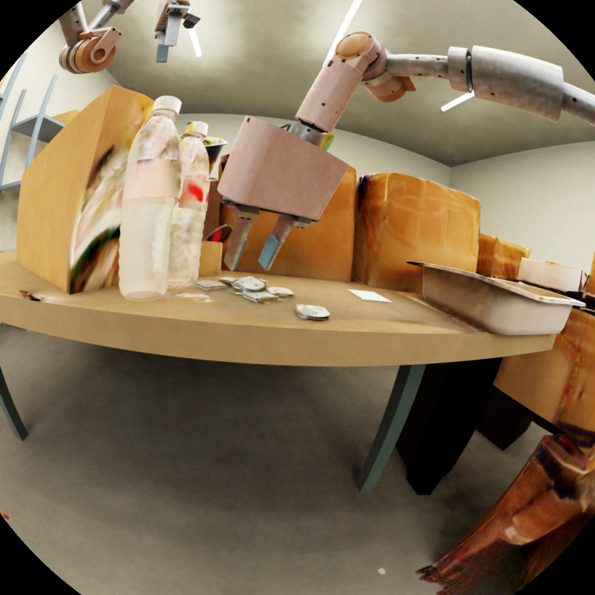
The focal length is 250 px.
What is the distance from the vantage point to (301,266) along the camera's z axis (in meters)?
0.507

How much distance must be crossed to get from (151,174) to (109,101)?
0.385 ft

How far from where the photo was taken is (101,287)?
25.5 centimetres

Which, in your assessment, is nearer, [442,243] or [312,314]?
[312,314]

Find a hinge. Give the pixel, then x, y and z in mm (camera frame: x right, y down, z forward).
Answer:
(253, 285), at (-56, -16, 317)

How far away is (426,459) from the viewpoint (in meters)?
0.668

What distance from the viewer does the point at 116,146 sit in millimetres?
197

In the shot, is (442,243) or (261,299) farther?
(442,243)

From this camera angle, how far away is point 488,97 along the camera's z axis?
0.443 feet

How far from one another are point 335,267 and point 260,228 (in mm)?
173

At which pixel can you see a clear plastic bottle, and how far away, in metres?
(141, 240), 0.213 metres

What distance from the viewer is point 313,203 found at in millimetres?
286

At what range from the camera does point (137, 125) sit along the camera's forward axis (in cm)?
20.7

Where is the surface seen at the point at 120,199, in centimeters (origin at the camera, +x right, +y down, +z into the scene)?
(-20.7, -11.5, 23.0)

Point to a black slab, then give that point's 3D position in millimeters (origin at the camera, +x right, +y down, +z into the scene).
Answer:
(463, 414), at (479, 338, 569)

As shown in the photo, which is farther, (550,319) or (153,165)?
(550,319)

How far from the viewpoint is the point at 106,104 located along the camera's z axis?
0.525 ft

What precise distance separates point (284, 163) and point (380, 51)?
17.2 centimetres

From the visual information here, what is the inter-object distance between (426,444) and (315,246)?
75.5 centimetres

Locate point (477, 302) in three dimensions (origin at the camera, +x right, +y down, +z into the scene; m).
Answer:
(0.244, 0.007, 0.283)

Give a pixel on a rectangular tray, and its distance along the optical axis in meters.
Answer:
(511, 303), 0.240 meters
